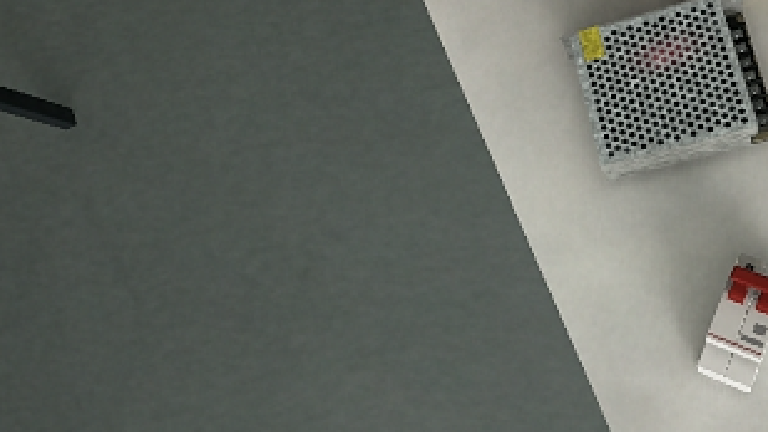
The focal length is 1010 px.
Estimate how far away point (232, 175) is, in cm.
164.2
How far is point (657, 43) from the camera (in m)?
0.698
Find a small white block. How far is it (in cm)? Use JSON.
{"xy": [724, 346], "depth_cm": 61.0}
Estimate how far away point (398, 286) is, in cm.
151.6
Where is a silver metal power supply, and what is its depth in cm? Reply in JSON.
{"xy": [664, 70], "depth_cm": 69.1}
